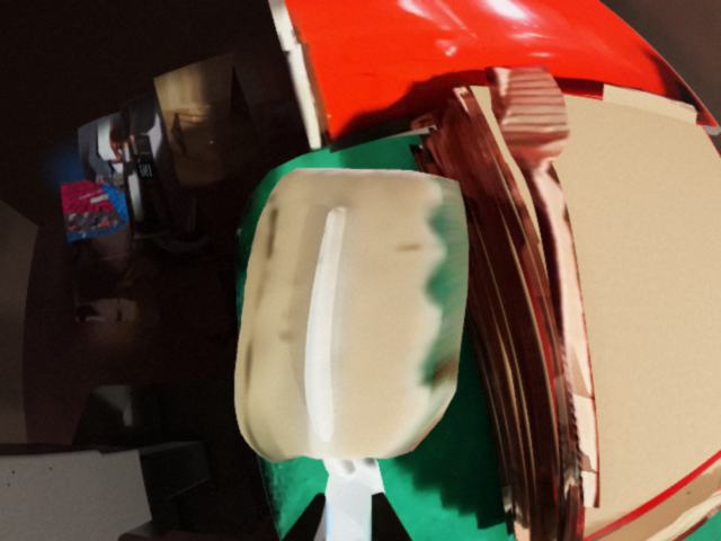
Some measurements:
closer one (the spot at x=719, y=245, the spot at x=328, y=3): The spot at x=719, y=245.
closer one (the cardboard sheet near x=527, y=311, the spot at x=436, y=400): The spot at x=436, y=400.
closer one (the spot at x=428, y=315, the stacked square sheet near x=523, y=211): The spot at x=428, y=315.
closer one (the spot at x=634, y=414, the spot at x=305, y=64): The spot at x=634, y=414.
